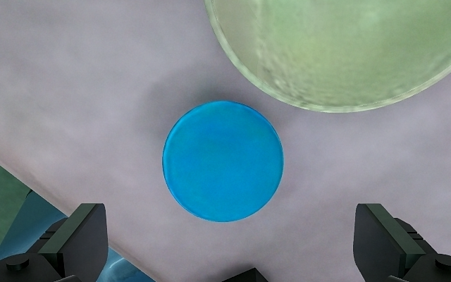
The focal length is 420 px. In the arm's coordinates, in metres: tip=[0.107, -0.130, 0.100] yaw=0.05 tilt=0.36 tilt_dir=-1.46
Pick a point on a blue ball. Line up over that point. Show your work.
Blue ball: at (238, 170)
Where the gripper would land: (227, 133)
Gap right in the image ≈ 0.005 m
Gap up in the image ≈ -0.012 m
Image right, in the arm's axes = (cos(yaw), sin(yaw)) = (cos(0.05), sin(0.05)) = (0.999, 0.050)
Image up, in the arm's axes = (-sin(yaw), cos(yaw)) = (-0.050, 0.999)
Move = gap right × image right + gap up × image up = 0.005 × (0.999, 0.050) + (-0.012) × (-0.050, 0.999) = (0.006, -0.012) m
Target = tip + move = (0.107, -0.130) + (0.006, -0.012) = (0.113, -0.142) m
Distance to move = √(0.006² + (-0.012)²) = 0.013 m
Lined up already (within 0.02 m)? 0.013 < 0.02, so yes
